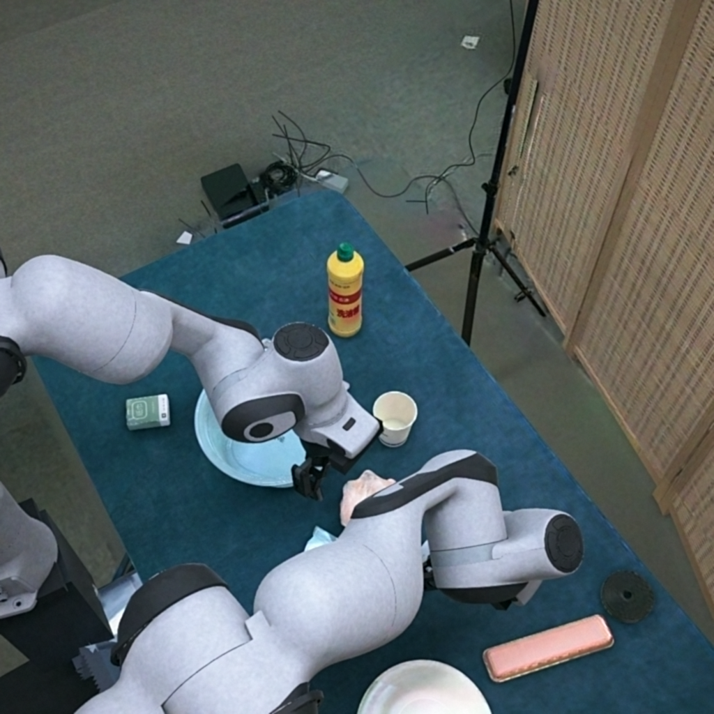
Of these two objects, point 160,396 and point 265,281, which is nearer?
point 160,396

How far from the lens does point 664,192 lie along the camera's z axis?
1915 millimetres

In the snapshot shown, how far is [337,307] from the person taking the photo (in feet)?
5.414

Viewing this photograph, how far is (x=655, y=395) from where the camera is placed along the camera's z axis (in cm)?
221.7

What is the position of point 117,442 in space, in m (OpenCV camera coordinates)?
(-0.421, 0.150, 1.605)

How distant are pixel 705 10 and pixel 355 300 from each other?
31.60 inches

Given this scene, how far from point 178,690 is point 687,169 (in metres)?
1.471

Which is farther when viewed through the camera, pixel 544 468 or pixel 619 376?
pixel 619 376

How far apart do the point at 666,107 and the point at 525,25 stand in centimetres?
32.3

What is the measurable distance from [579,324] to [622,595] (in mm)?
1146

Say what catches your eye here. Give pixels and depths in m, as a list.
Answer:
- black box [219, 188]: 2.890 m
- pink long case [526, 653]: 1.394 m
- yellow bottle [344, 317]: 1.672 m
- black tripod stand [530, 13]: 1.766 m
- paper cup [395, 433]: 1.549 m
- black round disc [628, 581]: 1.465 m

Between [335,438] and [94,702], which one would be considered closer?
[94,702]

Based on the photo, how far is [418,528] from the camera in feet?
3.140

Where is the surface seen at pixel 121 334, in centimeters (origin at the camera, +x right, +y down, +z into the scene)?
(-25.1, -2.4, 97.5)

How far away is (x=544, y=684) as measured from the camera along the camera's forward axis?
4.576 ft

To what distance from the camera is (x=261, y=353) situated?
48.37 inches

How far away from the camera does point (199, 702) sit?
76.9 centimetres

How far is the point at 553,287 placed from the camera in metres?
2.570
